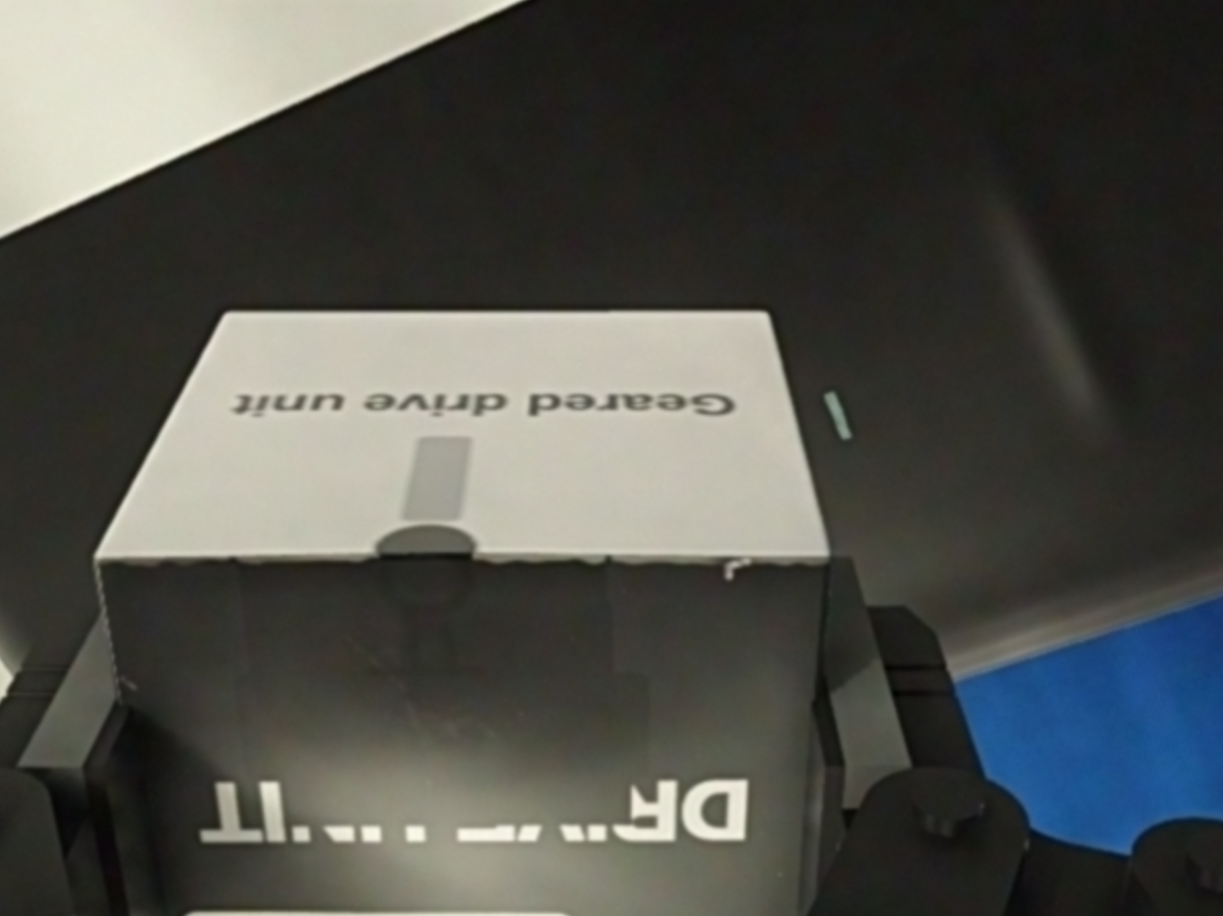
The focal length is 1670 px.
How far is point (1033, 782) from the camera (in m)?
0.535
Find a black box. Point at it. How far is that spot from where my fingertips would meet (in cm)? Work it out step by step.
Where the fingertips would meet: at (495, 653), depth ≈ 16.3 cm
Black box: at (407, 520), depth ≈ 13.4 cm
Ahead = object depth − fingertip depth = 13.4 − 16.3 = -2.9 cm
Right of the fingertips ≈ -0.5 cm
Down from the fingertips ≈ -1.2 cm
Total distance = √(ahead² + right² + down²) = √((-2.9)² + (-0.5)² + (-1.2)²) = 3.2 cm
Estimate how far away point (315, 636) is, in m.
0.133
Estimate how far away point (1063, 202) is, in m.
0.364
